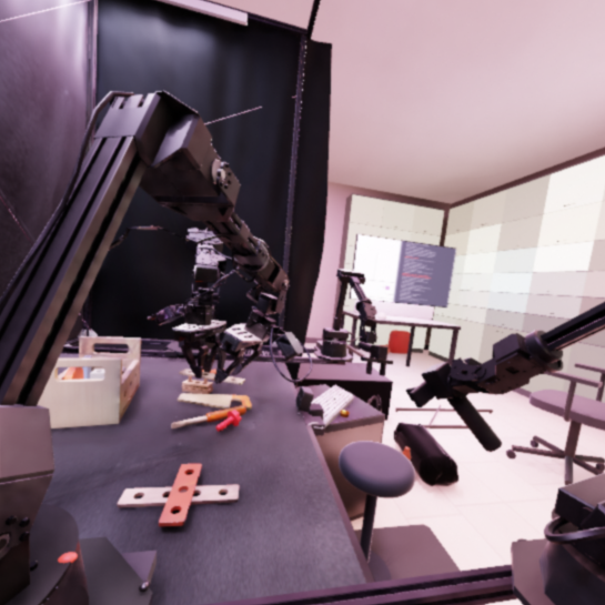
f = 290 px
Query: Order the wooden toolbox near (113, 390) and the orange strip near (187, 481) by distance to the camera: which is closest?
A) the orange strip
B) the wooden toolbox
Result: A
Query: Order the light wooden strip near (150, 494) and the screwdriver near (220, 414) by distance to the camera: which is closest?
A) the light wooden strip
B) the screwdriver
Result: A
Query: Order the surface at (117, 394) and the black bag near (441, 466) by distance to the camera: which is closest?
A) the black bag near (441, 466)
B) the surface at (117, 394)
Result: B
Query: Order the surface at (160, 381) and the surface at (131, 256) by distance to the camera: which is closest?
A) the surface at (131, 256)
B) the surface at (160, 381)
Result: B
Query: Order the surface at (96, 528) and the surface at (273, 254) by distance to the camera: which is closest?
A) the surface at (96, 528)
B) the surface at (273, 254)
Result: A
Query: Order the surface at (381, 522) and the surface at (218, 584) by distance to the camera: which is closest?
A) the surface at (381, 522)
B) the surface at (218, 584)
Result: B
